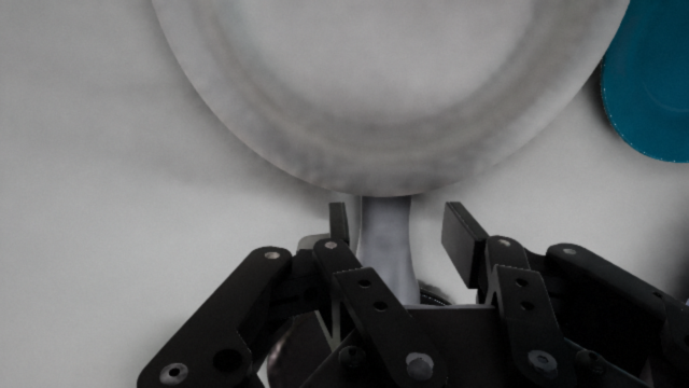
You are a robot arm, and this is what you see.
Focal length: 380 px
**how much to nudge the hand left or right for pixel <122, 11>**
Left 11.1 cm.

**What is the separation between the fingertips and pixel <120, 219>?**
Roughly 13.1 cm.

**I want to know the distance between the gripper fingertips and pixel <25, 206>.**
Roughly 17.2 cm.

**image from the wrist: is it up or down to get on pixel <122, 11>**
Up.

